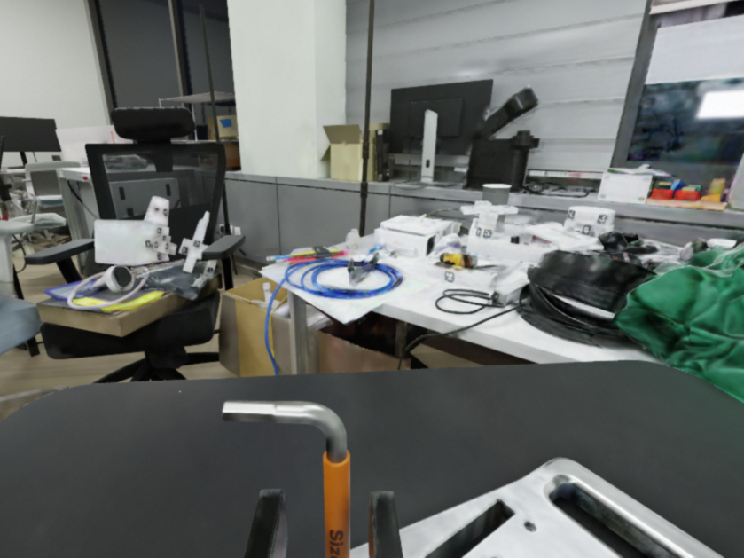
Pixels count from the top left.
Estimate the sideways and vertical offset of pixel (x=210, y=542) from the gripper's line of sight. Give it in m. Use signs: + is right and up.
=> -0.079, -0.128
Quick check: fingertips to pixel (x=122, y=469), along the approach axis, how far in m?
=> 0.139
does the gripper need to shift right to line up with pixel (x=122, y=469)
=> no
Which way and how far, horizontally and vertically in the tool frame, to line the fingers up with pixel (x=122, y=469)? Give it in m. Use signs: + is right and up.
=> -0.164, -0.127
